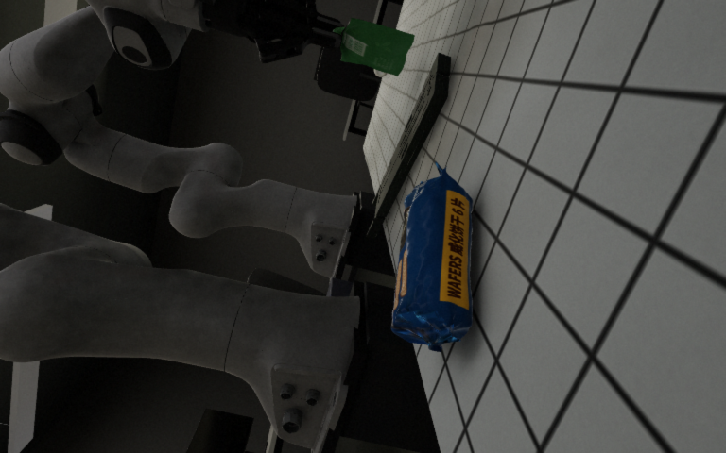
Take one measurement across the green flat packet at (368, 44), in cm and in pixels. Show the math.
Real size ≈ 9.2 cm
Edges: (341, 37), (406, 55)
Size in pixels = √((406 − 341)² + (55 − 37)²) = 67 px
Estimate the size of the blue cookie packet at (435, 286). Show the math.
Real size ≈ 9.7 cm
Edges: (429, 349), (447, 173)
Size in pixels = √((447 − 429)² + (349 − 173)²) = 177 px
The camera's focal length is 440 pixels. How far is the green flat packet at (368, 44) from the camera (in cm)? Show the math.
Depth = focal length × real size ÷ size in pixels = 440 × 9.2 ÷ 67 = 60.4 cm
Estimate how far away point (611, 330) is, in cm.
12.4
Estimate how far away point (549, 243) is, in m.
0.168
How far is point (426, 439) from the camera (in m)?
0.535
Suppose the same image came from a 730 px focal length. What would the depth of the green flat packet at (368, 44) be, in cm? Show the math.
Depth = focal length × real size ÷ size in pixels = 730 × 9.2 ÷ 67 = 100.2 cm
